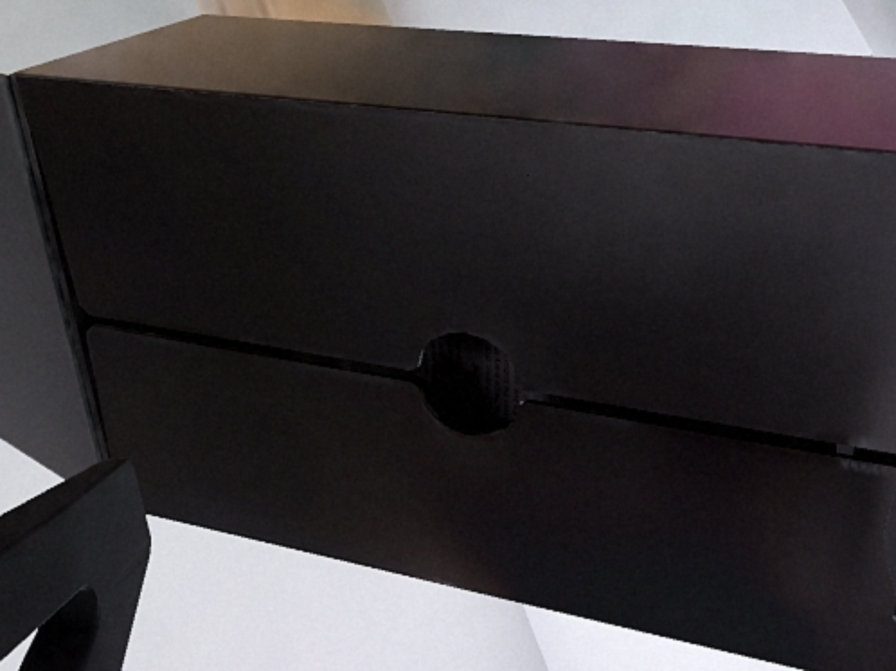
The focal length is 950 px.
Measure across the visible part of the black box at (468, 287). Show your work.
Physical size ≈ 10.9 cm
Edge pixels: (450, 586), (485, 32)
Size in the image = sqrt((485 - 450)^2 + (586 - 32)^2) = 555 px
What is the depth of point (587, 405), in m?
0.186
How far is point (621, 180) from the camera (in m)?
0.141
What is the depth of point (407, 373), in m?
0.220
